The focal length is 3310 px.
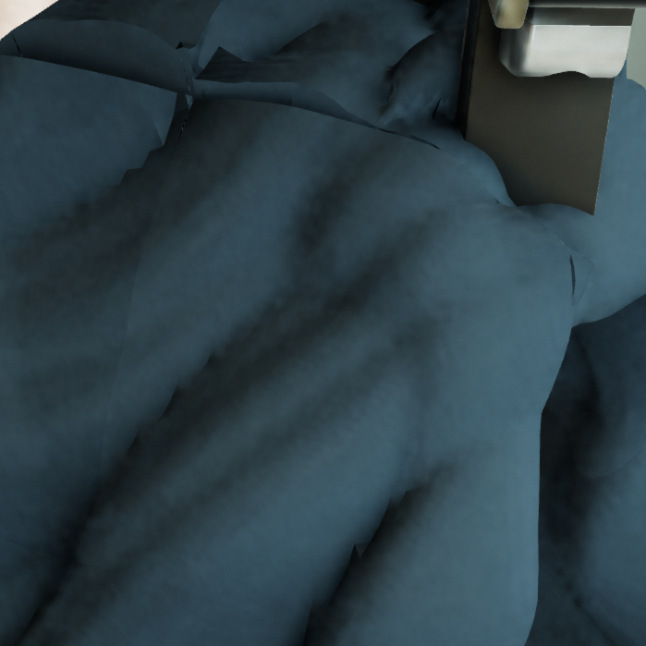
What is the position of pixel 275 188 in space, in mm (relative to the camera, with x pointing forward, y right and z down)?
(491, -7, -20)

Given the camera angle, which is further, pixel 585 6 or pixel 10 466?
pixel 10 466

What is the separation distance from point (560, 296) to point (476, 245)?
16 millimetres

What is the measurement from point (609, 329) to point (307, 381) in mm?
105

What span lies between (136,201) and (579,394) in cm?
12.3

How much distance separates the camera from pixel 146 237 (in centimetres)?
49.9

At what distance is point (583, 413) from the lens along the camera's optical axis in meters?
0.59

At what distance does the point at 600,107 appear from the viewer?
492 millimetres

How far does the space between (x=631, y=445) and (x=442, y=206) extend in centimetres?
11.7

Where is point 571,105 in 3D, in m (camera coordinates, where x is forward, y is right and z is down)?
(0.491, 0.037, -0.032)

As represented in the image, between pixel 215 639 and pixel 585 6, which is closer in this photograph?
pixel 585 6

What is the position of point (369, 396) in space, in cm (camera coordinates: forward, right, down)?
(47.8, 0.7, 1.1)

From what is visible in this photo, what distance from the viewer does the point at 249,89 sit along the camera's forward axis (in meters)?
0.50

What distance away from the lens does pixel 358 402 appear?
47.8 centimetres

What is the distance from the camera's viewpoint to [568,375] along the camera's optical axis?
596mm

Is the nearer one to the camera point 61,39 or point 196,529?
point 196,529

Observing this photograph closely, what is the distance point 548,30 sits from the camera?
1.544 feet

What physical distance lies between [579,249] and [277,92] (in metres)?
0.05

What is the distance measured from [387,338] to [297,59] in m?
0.05

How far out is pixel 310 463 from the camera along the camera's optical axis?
47.7 centimetres

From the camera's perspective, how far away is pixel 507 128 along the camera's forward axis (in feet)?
1.61
